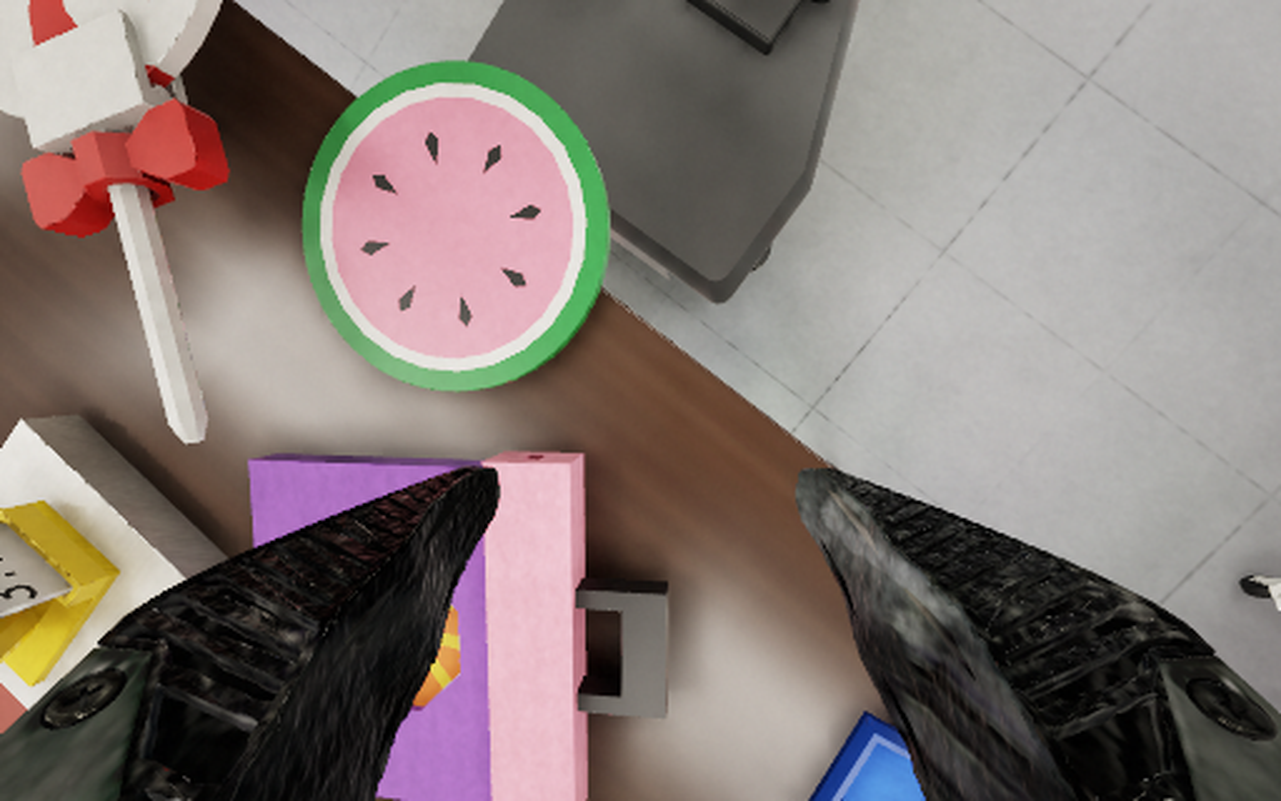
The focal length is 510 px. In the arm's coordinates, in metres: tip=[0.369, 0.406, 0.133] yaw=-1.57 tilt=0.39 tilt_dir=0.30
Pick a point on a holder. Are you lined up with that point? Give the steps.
Holder: pixel (21, 634)
Going straight down, the gripper lands at: (675, 409)
Offset right in the image ≈ -0.267 m
Offset up in the image ≈ -0.092 m
Image right, in the arm's axes = (cos(yaw), sin(yaw)) = (cos(-1.57), sin(-1.57)) = (0.001, -1.000)
Image up, in the arm's axes = (-sin(yaw), cos(yaw)) = (1.000, 0.001)
Move = offset right * image right + offset up * image up = -0.267 * (0.001, -1.000) + (-0.092) * (1.000, 0.001) = (-0.092, 0.267) m
Goal = tip + move = (0.369, 0.406) + (-0.092, 0.267) = (0.277, 0.673) m
Distance to move = sqrt((-0.092)^2 + 0.267^2) = 0.282 m
Lined up (within 0.02 m)? 0.282 >= 0.02, so no
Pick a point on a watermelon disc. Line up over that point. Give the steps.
Watermelon disc: pixel (421, 259)
Going straight down, the gripper lands at: (675, 409)
Offset right in the image ≈ -0.105 m
Offset up in the image ≈ 0.062 m
Image right, in the arm's axes = (cos(yaw), sin(yaw)) = (cos(-1.57), sin(-1.57)) = (0.001, -1.000)
Image up, in the arm's axes = (-sin(yaw), cos(yaw)) = (1.000, 0.001)
Move = offset right * image right + offset up * image up = -0.105 * (0.001, -1.000) + 0.062 * (1.000, 0.001) = (0.062, 0.105) m
Goal = tip + move = (0.369, 0.406) + (0.062, 0.105) = (0.431, 0.511) m
Distance to move = sqrt(0.062^2 + 0.105^2) = 0.122 m
Already lined up (within 0.02 m)? 0.122 >= 0.02, so no
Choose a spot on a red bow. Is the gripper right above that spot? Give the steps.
Red bow: pixel (81, 211)
Going straight down, the gripper lands at: (675, 409)
Offset right in the image ≈ -0.205 m
Offset up in the image ≈ 0.072 m
Image right, in the arm's axes = (cos(yaw), sin(yaw)) = (cos(-1.57), sin(-1.57)) = (0.001, -1.000)
Image up, in the arm's axes = (-sin(yaw), cos(yaw)) = (1.000, 0.001)
Move = offset right * image right + offset up * image up = -0.205 * (0.001, -1.000) + 0.072 * (1.000, 0.001) = (0.072, 0.205) m
Goal = tip + move = (0.369, 0.406) + (0.072, 0.205) = (0.441, 0.611) m
Distance to move = sqrt(0.072^2 + 0.205^2) = 0.217 m
Lined up (within 0.02 m)? 0.217 >= 0.02, so no
